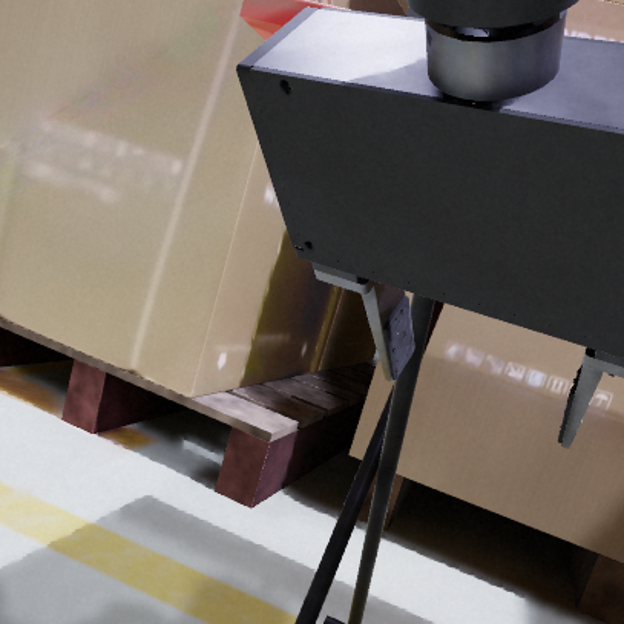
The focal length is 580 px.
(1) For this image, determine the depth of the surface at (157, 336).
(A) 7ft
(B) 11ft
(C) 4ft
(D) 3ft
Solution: C
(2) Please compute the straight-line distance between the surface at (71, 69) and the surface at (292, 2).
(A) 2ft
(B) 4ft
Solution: B
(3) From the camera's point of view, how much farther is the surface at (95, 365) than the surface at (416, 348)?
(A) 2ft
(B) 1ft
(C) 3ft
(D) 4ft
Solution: C
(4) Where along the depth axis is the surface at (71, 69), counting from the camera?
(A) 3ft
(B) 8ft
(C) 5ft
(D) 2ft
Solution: C
